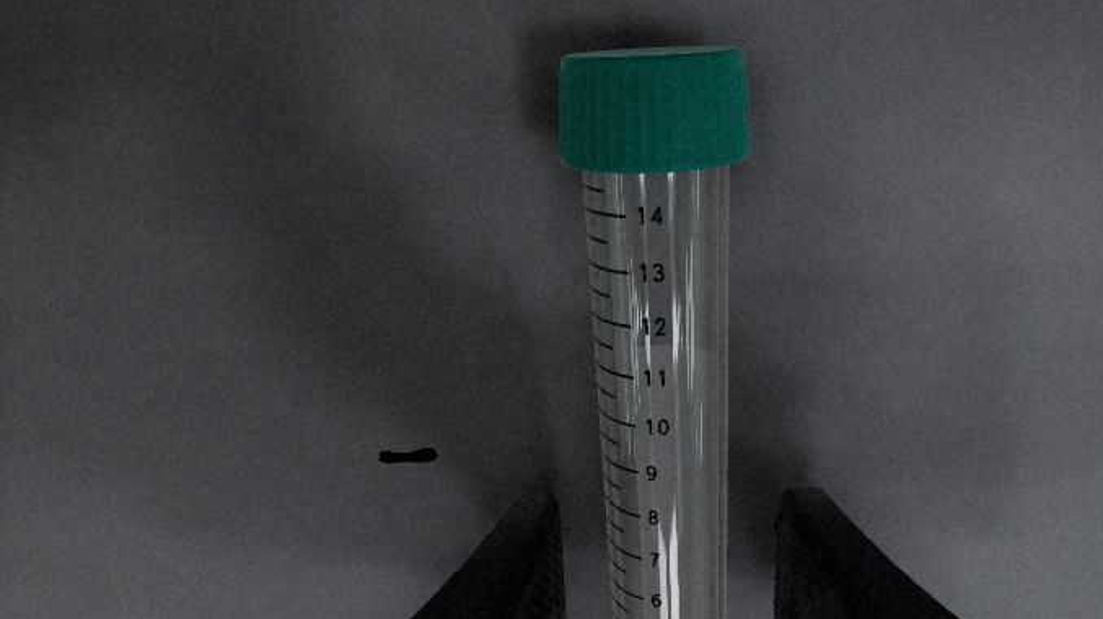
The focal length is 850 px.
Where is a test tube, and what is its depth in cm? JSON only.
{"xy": [685, 507], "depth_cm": 10.4}
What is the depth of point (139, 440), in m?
0.121
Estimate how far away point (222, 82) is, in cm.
10.4
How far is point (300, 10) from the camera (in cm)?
10.1
